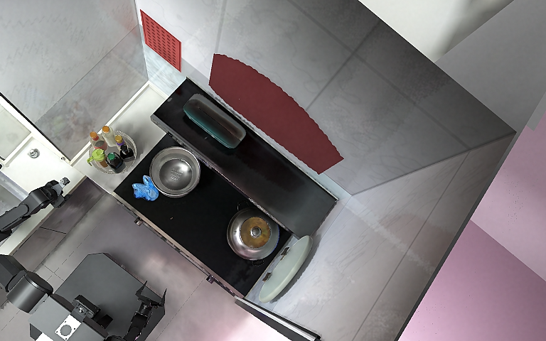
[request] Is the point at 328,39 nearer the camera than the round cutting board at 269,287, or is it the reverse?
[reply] The point at 328,39
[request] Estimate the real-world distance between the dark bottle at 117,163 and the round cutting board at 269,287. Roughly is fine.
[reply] 98 cm
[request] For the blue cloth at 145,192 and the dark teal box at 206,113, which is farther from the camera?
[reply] The blue cloth
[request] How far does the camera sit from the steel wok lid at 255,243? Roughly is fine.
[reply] 217 cm
